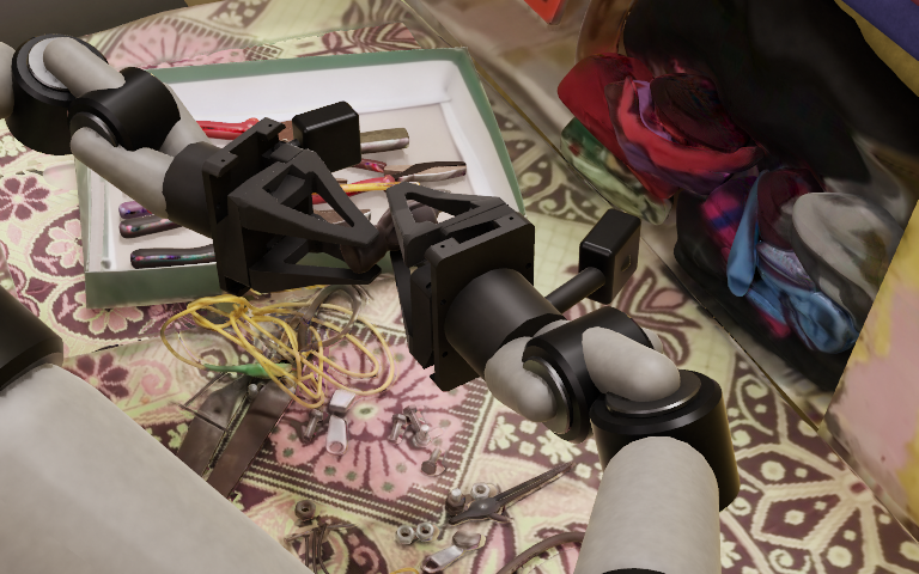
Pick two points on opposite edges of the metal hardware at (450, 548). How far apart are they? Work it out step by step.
Real size ≈ 4.5 cm
Edge pixels: (422, 566), (477, 533)
Apparent size = √((477 − 422)² + (566 − 533)²) = 64 px
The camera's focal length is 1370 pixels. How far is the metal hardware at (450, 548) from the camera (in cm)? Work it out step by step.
Distance = focal length × real size / apparent size = 1370 × 4.5 / 64 = 96.3 cm
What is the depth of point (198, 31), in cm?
134.3
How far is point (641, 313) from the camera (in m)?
1.125
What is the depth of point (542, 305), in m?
0.746
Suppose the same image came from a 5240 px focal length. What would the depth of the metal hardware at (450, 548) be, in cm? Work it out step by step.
Distance = focal length × real size / apparent size = 5240 × 4.5 / 64 = 368.4 cm
